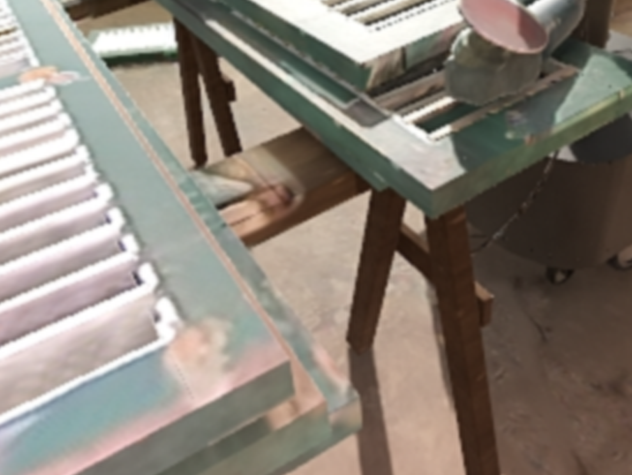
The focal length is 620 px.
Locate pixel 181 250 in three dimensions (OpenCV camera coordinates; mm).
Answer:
(-100, 6, 467)

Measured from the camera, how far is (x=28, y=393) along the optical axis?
1.315 ft

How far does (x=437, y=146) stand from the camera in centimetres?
61.1

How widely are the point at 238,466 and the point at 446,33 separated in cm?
52.7

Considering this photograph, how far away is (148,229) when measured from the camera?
0.489 metres

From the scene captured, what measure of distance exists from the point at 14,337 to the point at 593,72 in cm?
62.2

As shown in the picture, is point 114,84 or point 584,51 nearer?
point 584,51

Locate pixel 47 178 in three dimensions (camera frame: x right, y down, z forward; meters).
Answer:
(-0.243, -0.056, 0.559)

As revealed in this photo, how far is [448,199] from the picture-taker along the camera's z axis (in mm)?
584

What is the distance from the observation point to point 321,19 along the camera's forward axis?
2.508 ft

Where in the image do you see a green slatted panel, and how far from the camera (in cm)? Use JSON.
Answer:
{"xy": [577, 104], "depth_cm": 63.7}

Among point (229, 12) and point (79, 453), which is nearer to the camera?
point (79, 453)

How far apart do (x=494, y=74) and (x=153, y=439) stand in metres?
0.449

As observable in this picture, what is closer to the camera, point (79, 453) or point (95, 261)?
point (79, 453)

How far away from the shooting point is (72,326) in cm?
41.4

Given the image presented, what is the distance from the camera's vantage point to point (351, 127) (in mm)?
652

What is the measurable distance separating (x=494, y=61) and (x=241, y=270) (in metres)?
0.314

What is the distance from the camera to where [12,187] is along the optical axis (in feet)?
1.803
